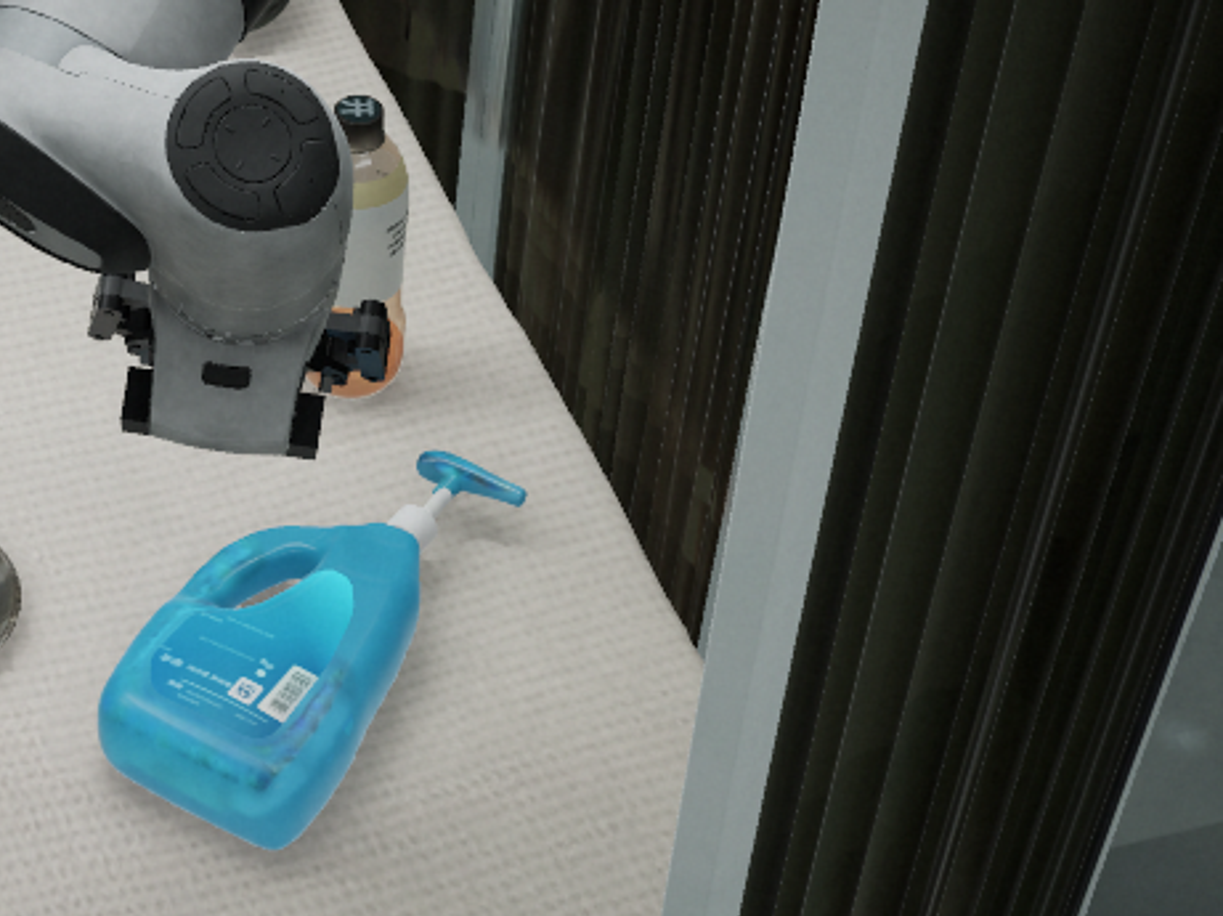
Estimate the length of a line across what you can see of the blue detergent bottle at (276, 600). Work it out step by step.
Real size ≈ 13.0 cm
Endpoints: (210, 557), (394, 678)
Size in pixels = √((394 − 210)² + (678 − 557)²) = 220 px
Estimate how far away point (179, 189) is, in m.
1.144
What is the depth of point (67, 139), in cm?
117.2
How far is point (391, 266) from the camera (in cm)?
173.4
